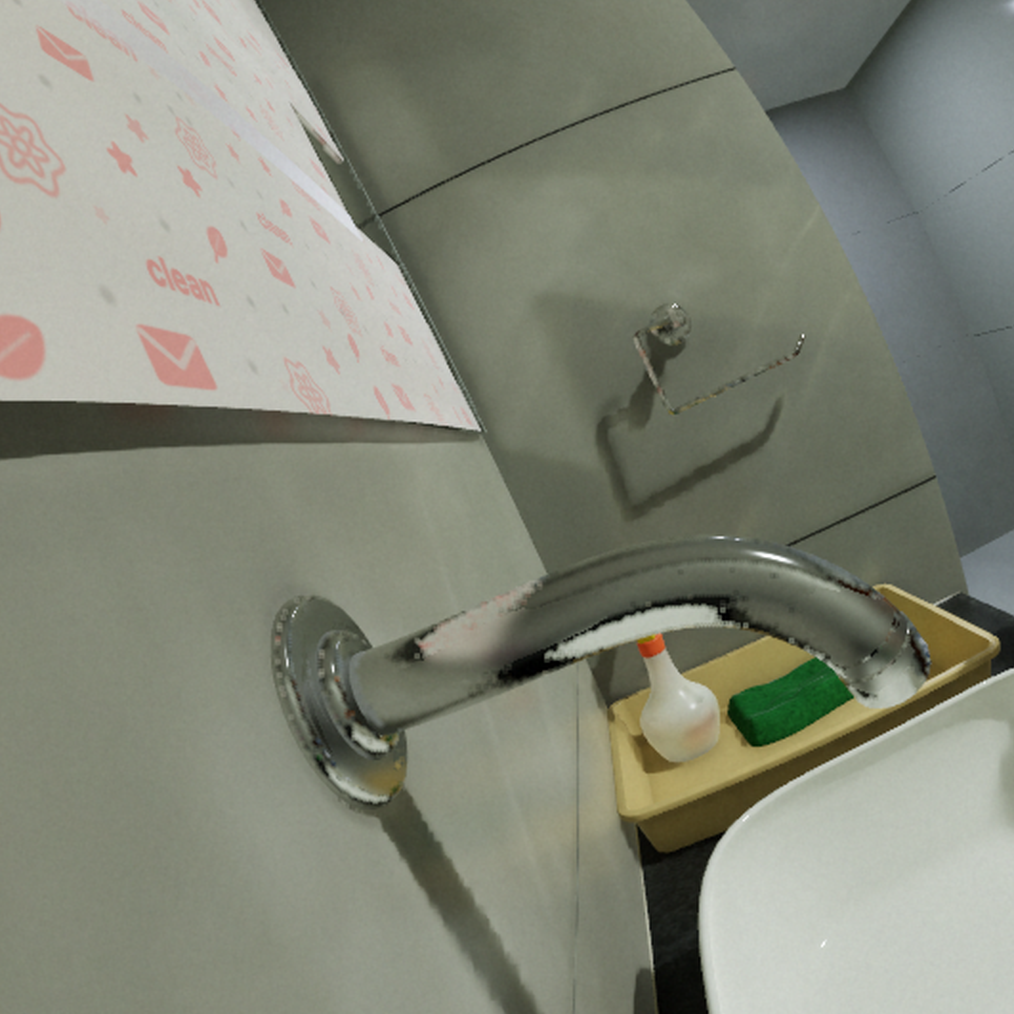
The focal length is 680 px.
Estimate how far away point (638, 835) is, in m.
0.659
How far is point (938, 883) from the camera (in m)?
0.350
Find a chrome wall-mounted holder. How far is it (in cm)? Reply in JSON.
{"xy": [671, 316], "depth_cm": 70.5}
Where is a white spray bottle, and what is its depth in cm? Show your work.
Pixel: (690, 709)
Edges: (645, 705), (718, 705)
Span in the image = 718 - 645 = 73 px
Physical span ~ 8.5 cm
Distance from the camera = focal length * physical span / span in the image = 680 * 8.5 / 73 = 79.2 cm
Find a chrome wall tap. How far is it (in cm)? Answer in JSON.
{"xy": [873, 655], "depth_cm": 15.9}
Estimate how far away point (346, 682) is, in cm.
18.4
